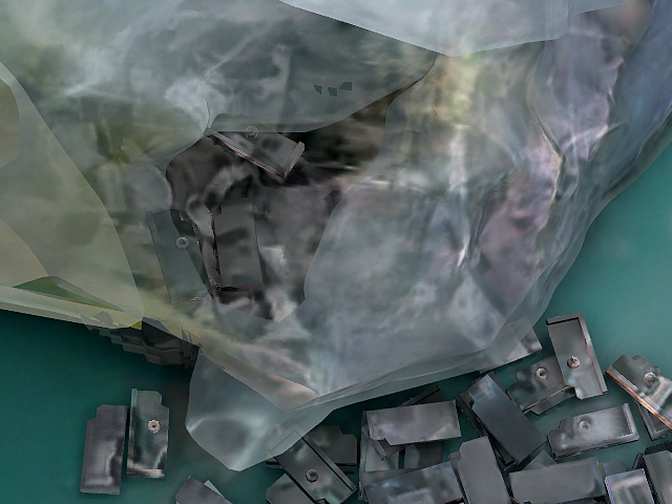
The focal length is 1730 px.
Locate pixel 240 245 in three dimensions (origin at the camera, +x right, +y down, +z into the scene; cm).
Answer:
(-2.1, -0.2, 38.1)

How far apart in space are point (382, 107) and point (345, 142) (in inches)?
0.53

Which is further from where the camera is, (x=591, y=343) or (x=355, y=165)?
(x=591, y=343)

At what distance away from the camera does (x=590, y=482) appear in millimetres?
400

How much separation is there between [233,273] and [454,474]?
0.071 m

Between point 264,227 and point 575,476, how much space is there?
93mm

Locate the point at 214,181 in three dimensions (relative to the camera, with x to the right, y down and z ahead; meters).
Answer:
(-0.027, -0.016, 0.383)

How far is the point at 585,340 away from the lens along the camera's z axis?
0.415m

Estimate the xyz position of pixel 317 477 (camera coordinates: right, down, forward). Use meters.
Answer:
(-0.004, 0.052, 0.397)

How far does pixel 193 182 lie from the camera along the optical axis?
14.99 inches

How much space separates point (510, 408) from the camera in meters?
0.406

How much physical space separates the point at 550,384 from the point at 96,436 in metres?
0.109

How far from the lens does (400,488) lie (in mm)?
397

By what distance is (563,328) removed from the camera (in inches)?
16.40

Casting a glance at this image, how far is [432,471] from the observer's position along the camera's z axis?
399 millimetres

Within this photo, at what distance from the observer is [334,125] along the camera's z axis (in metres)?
0.391

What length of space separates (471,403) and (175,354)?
7.2 centimetres

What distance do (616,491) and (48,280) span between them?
0.454 feet

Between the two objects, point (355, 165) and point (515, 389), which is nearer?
point (355, 165)

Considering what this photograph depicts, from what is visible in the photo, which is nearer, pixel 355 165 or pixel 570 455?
pixel 355 165

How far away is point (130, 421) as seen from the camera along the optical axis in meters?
0.406
